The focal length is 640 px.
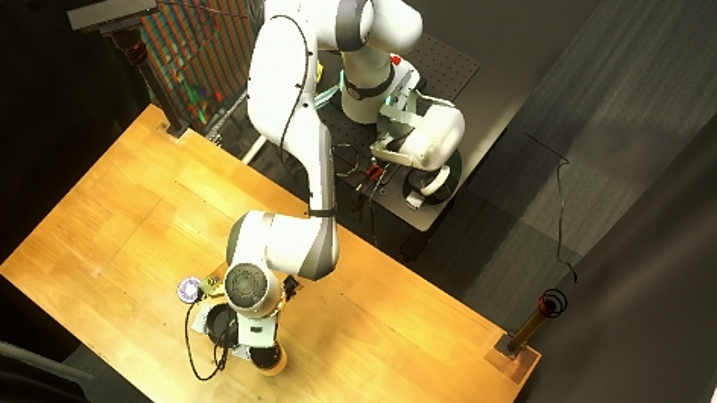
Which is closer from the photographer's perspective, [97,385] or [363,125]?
[363,125]

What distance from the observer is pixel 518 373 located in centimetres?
144.5

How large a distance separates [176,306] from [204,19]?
1114 mm

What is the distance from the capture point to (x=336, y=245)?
1.066m

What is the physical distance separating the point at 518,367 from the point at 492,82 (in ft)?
2.497

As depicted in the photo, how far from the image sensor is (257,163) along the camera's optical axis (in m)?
2.648

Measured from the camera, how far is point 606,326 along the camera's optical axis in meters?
1.069

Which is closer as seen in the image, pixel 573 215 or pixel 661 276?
pixel 661 276

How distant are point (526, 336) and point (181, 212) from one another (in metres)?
0.883

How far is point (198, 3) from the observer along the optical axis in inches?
83.47

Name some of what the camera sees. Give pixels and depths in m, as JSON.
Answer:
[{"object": "white vr headset", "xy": [418, 143], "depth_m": 1.458}]

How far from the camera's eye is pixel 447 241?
8.168 feet

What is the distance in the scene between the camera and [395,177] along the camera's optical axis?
166.6cm

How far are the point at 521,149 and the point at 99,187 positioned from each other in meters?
1.674

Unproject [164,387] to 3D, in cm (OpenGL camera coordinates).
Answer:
(-44.6, -42.7, -144.5)

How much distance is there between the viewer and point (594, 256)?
144.2cm

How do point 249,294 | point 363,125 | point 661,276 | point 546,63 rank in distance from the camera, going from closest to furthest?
1. point 661,276
2. point 249,294
3. point 363,125
4. point 546,63

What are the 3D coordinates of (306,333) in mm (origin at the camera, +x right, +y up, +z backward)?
(-123, -308, -1489)
